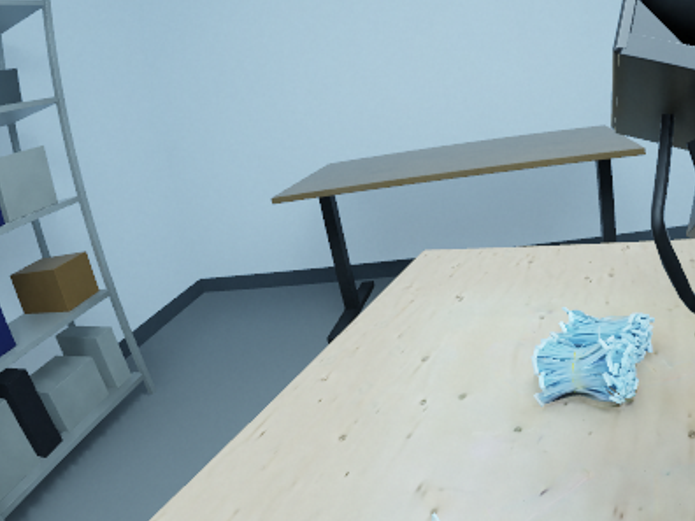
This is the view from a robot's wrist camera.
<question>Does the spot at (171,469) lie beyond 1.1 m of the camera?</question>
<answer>Yes</answer>
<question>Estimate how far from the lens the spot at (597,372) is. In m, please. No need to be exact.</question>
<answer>Approx. 0.4 m</answer>
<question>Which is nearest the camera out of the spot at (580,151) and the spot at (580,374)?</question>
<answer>The spot at (580,374)</answer>
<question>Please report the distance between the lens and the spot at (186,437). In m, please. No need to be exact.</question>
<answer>Approx. 1.8 m</answer>
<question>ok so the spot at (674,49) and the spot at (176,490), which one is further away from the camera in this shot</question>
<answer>The spot at (176,490)</answer>
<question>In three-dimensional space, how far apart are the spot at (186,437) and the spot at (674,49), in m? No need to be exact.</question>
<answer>Approx. 2.0 m</answer>
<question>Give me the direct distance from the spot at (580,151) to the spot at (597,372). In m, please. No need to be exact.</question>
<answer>Approx. 1.5 m</answer>
